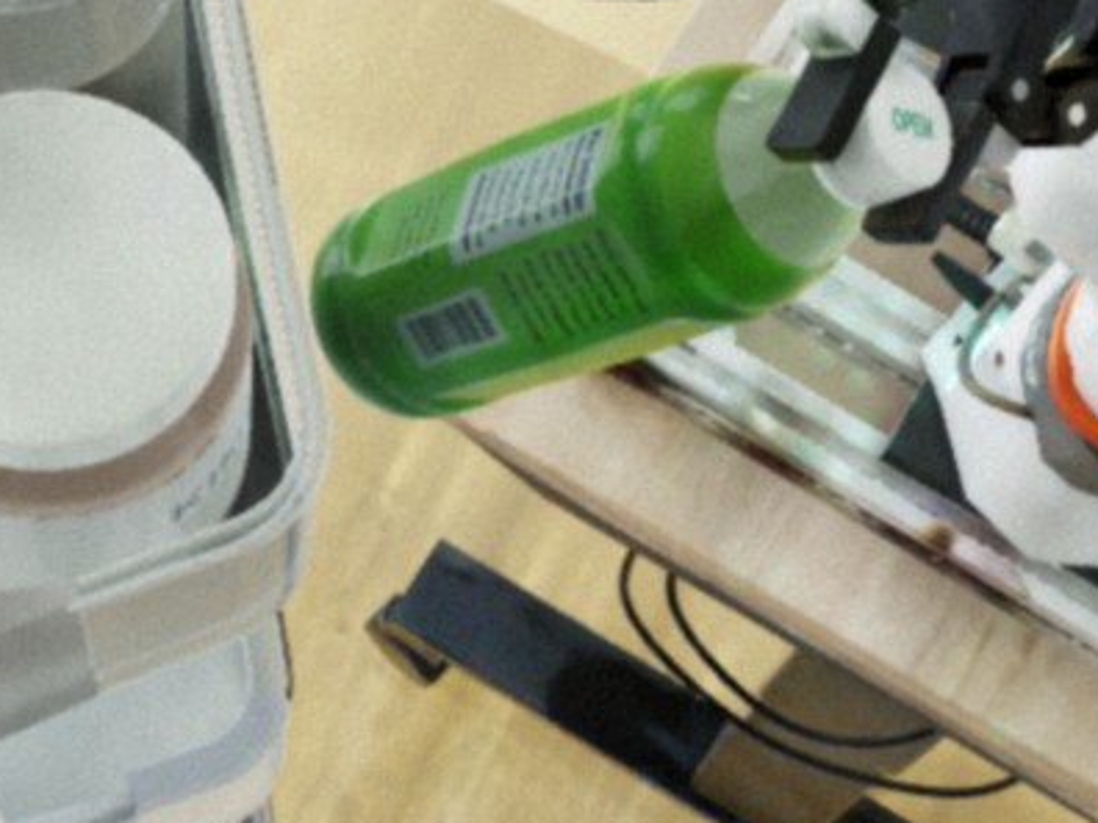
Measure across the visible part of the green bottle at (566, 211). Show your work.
Actual span ≈ 6.7 cm
Opposite edges: (532, 125), (626, 361)
Span in pixels = √((626 - 532)² + (361 - 125)²) = 254 px
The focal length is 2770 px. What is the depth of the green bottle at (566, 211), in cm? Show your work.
Distance from the camera = focal length × actual span / span in pixels = 2770 × 6.7 / 254 = 73.1 cm
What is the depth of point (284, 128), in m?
2.29
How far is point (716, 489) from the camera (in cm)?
148.1
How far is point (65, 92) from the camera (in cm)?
55.3
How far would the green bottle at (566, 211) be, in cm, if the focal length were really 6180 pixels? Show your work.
Distance from the camera = focal length × actual span / span in pixels = 6180 × 6.7 / 254 = 163.0 cm
